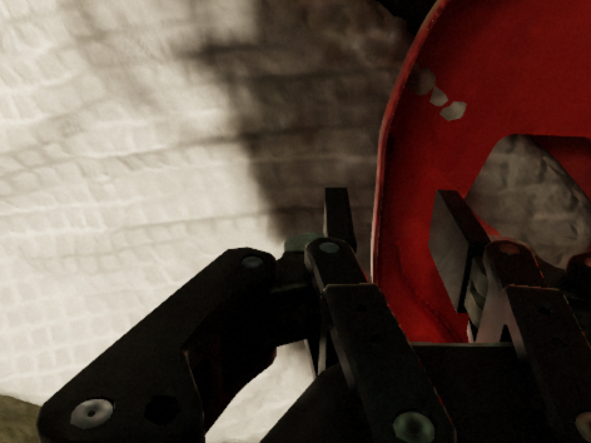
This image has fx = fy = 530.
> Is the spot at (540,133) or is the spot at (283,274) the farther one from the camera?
the spot at (540,133)
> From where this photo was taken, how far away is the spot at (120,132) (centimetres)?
22.9 cm
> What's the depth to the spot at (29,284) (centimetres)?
29.7 cm
